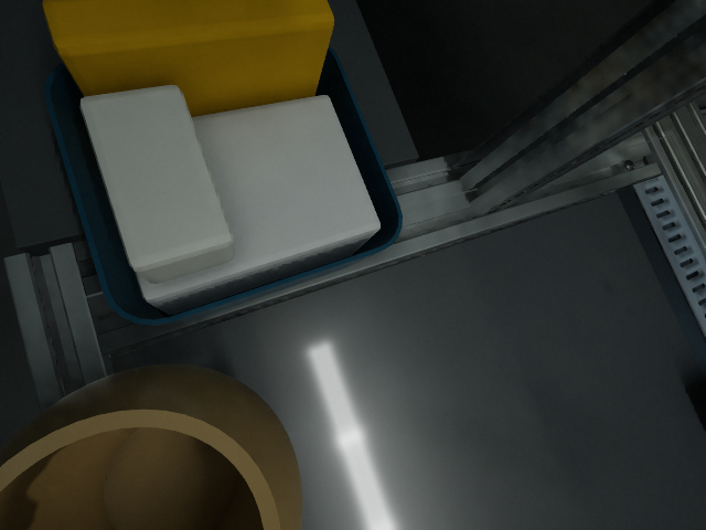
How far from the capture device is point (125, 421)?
0.332 ft

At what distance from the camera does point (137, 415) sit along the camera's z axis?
0.102 m

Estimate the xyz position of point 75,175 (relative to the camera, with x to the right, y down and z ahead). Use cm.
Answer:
(-10.7, -3.5, 14.6)

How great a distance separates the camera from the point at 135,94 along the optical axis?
0.130 m

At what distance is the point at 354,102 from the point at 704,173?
13.84 inches

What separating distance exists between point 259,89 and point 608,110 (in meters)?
0.153

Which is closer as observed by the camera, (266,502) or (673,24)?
(266,502)

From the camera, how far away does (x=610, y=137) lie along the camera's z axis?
0.557ft

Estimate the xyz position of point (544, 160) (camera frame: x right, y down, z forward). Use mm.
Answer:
(101, -55, 200)

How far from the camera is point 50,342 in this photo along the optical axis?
0.180 m

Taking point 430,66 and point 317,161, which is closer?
point 317,161

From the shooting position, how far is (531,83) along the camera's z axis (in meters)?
1.388

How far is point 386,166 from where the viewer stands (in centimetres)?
25.2

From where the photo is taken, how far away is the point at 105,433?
0.163 meters

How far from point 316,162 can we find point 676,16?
0.144 meters

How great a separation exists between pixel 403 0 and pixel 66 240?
4.821 ft
